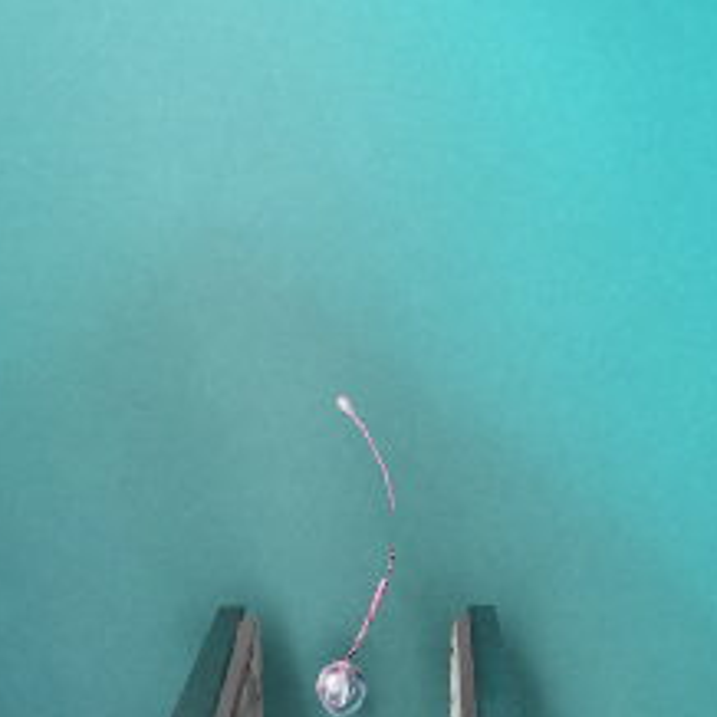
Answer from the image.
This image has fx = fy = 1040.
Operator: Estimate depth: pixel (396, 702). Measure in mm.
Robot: 179 mm
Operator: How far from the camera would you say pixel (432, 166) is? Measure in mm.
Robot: 182 mm
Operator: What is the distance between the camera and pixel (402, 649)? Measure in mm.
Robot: 180 mm
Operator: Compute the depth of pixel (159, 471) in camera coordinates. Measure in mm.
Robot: 183 mm
